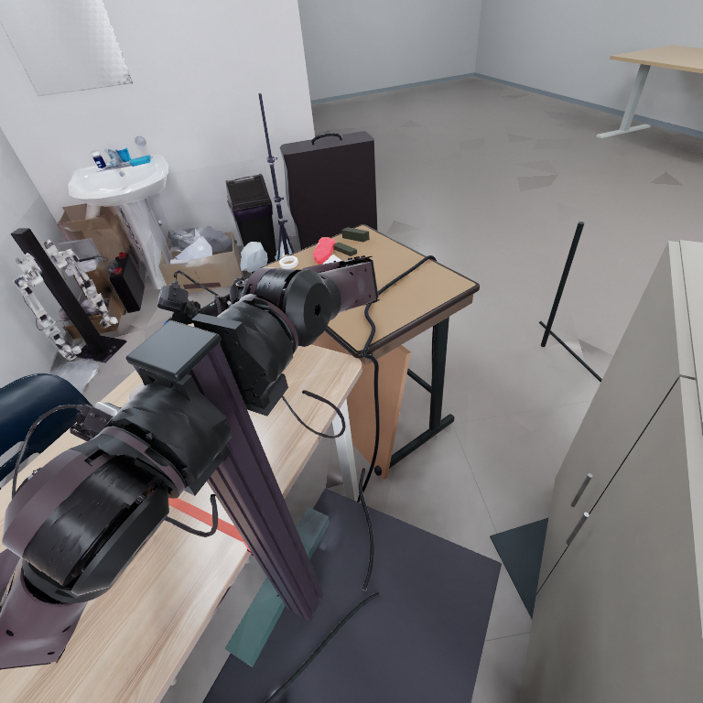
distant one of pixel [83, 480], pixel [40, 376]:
pixel [40, 376]
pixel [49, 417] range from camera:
44.9 inches
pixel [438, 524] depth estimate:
60.4 inches
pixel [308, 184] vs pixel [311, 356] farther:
pixel [308, 184]
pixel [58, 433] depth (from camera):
45.9 inches
